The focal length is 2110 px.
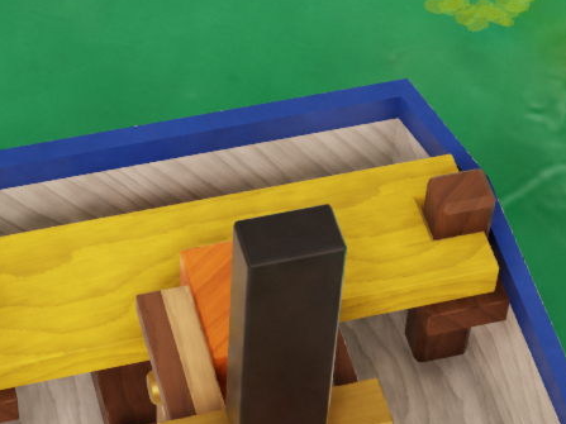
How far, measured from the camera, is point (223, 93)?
597mm

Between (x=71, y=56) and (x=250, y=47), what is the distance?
0.051 meters

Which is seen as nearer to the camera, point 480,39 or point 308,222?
point 308,222

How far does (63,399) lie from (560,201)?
0.184 metres

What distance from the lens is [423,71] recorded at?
60.5 centimetres

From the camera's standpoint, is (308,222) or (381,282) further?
(381,282)

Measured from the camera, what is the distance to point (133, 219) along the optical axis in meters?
0.418

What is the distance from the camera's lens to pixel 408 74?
0.604m

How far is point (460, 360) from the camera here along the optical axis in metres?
0.456

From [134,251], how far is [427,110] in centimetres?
7.2

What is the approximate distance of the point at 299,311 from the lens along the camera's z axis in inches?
13.10

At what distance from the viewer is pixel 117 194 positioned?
44.5 centimetres

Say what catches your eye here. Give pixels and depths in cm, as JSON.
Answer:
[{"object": "black handle", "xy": [299, 334], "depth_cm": 33.8}]

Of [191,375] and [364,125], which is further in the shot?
[364,125]

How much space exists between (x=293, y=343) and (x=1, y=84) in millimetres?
274

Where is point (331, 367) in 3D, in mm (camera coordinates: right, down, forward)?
(8, 26, 348)

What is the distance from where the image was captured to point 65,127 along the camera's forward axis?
1.923ft

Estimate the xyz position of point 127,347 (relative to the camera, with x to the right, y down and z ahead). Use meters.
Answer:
(-0.030, 0.026, 0.402)
